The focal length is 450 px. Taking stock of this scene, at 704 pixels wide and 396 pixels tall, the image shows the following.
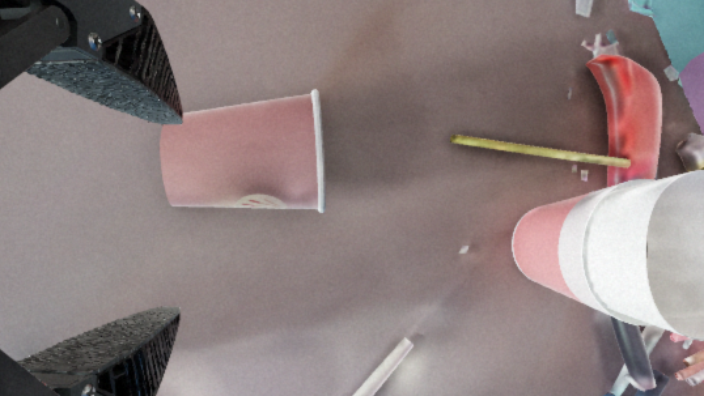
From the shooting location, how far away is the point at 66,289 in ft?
0.888

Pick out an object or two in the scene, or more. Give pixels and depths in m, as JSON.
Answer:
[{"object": "red utility knife", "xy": [624, 98], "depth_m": 0.331}]

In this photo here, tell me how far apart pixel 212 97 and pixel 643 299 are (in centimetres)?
26.4

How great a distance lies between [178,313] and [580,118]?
0.311 metres

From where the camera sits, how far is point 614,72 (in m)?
0.332

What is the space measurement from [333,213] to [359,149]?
48mm

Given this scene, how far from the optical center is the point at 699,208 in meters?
0.246

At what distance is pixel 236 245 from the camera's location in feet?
0.958

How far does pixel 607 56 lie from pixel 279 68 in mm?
236

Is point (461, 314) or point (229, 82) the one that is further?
point (461, 314)

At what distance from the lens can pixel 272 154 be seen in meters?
0.236

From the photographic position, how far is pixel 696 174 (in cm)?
21.6

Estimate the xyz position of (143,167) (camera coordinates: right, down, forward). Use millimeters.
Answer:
(-136, -19, 283)

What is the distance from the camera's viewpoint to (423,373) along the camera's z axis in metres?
0.313

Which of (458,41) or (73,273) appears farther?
(458,41)

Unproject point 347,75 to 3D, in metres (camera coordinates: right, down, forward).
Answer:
(-0.005, -0.085, 0.312)

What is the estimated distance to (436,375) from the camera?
0.314 meters
